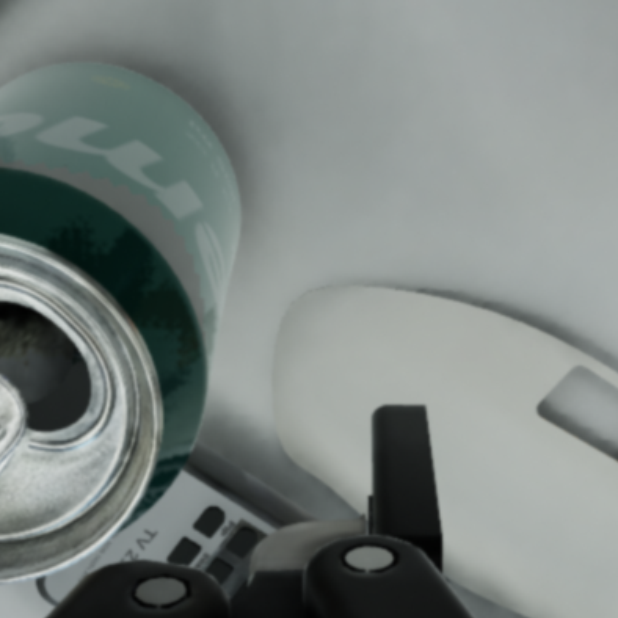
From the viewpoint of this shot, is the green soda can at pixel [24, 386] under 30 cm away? Yes.
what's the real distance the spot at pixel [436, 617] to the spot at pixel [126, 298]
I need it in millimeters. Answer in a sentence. The segment joining the spot at pixel [436, 617] and the spot at pixel [126, 298] has a length of 91 mm.
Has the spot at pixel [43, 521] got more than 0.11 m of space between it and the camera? Yes.
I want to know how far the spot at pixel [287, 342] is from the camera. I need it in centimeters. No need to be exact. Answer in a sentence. Relative to the camera, the spot at pixel [287, 342] sits at a depth of 31 cm.
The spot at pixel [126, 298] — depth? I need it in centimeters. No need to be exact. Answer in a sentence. The camera is separated from the spot at pixel [126, 298] by 19 cm.
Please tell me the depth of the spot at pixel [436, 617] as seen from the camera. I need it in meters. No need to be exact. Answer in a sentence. From where the picture was taken, the spot at pixel [436, 617] is about 0.11 m away.
